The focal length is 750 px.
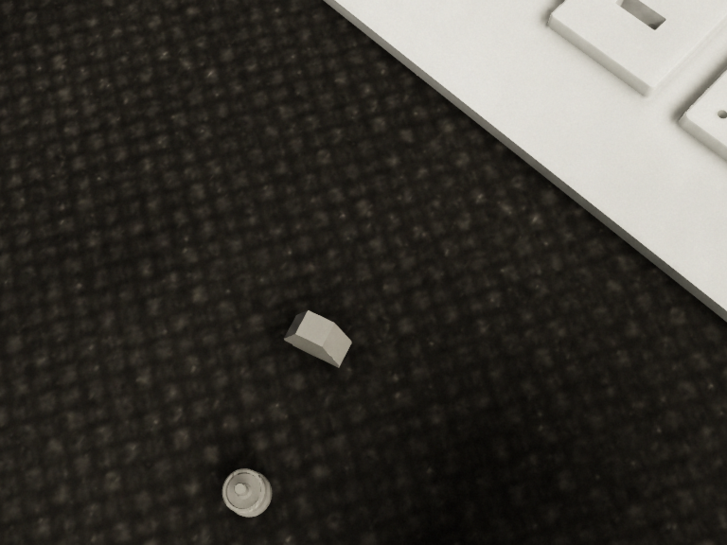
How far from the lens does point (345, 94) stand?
30.3 cm

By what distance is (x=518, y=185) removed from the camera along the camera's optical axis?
11.34 inches

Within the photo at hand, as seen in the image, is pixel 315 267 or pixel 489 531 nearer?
pixel 489 531

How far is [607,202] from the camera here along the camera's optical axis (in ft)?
0.912

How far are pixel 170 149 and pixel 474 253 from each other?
0.126m

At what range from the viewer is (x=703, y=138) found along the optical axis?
28.2 centimetres

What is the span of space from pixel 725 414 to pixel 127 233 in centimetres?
22.3

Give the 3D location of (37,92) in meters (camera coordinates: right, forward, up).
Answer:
(-0.134, 0.304, 0.074)

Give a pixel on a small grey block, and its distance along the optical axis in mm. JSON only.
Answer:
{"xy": [328, 339], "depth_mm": 240}

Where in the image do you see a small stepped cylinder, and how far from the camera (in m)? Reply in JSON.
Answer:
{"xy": [255, 496], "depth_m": 0.234}

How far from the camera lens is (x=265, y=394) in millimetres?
260

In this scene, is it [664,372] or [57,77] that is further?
[57,77]

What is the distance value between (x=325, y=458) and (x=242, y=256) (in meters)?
0.080

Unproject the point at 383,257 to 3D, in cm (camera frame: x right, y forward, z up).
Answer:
(0.8, 27.8, 0.5)

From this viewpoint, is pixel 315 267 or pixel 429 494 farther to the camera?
pixel 315 267

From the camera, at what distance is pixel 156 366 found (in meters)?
0.263

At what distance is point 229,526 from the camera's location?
0.244m

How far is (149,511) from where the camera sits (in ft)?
0.807
